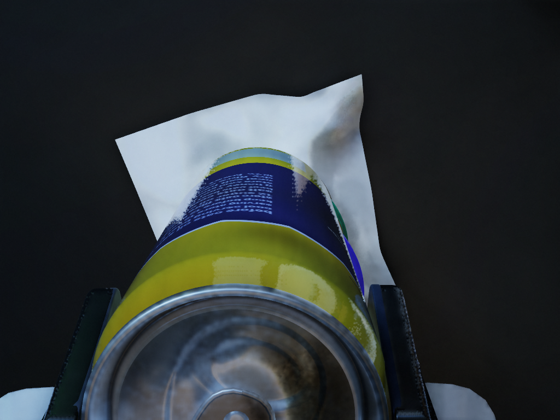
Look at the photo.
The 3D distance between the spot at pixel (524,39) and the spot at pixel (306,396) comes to 0.34 metres.
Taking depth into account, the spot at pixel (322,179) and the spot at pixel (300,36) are 0.09 metres apart.
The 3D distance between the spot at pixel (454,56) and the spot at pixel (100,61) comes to 0.21 metres.
